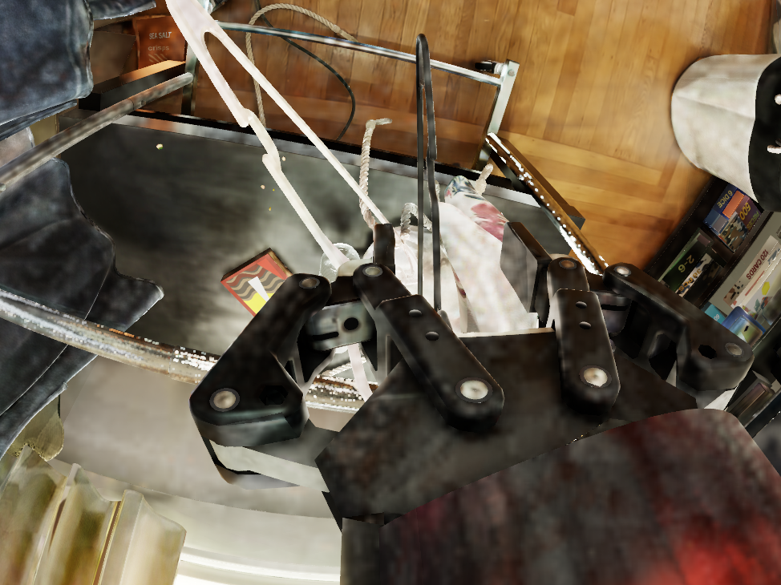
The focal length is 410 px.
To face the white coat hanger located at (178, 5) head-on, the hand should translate 15 centimetres to the left and 12 centimetres up.
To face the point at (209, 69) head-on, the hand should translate 13 centimetres to the left and 7 centimetres up.
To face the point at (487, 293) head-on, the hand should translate 5 centimetres to the right and 8 centimetres down.
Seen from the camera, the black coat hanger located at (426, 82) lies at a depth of 31 centimetres.
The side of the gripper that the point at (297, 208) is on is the left.
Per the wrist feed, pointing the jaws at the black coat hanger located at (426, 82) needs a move up.
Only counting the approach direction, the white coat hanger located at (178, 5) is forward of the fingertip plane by 9 centimetres.
